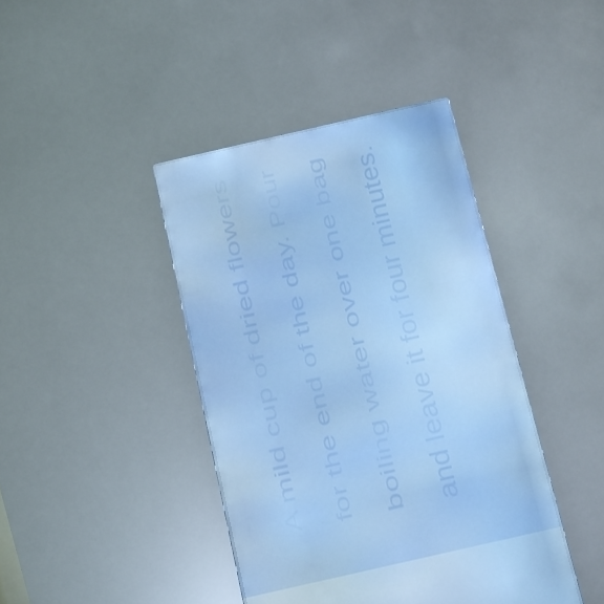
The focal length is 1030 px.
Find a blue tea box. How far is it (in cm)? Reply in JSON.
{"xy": [387, 422], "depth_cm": 21.5}
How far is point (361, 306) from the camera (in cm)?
21.9
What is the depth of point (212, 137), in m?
0.312
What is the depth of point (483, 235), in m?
0.221
